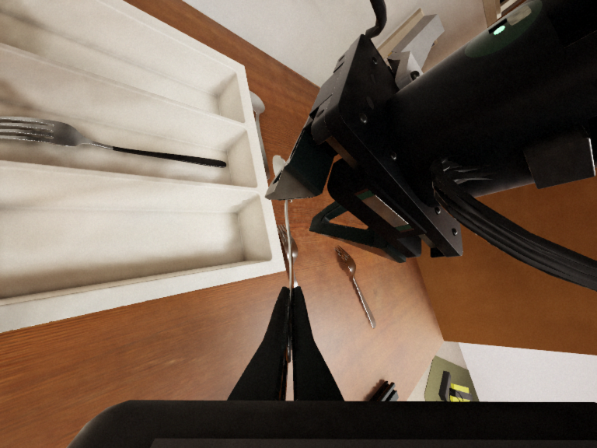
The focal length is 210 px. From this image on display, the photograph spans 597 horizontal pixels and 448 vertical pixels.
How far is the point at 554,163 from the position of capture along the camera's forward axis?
58 millimetres

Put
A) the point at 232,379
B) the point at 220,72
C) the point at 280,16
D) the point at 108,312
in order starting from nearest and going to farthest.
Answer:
the point at 108,312 → the point at 232,379 → the point at 220,72 → the point at 280,16

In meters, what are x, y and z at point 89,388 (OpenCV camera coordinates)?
(-0.172, 0.135, 0.175)

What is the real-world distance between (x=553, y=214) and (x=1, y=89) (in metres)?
0.90

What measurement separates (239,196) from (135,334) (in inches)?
7.05

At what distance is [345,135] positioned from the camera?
0.07 m

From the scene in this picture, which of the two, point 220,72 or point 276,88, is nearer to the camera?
point 220,72

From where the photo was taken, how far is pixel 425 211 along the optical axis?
0.301ft

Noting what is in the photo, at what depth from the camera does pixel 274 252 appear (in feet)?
0.89

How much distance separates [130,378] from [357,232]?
0.784 feet

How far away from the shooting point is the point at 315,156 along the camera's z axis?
9.8 cm

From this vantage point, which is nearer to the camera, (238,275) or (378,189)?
(378,189)

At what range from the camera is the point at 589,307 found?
455 millimetres

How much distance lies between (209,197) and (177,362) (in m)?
0.18

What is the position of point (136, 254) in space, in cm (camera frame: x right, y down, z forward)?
(-16.8, 3.2, 22.1)

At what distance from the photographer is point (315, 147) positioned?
9.9cm

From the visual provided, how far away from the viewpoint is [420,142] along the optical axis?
7.7 cm
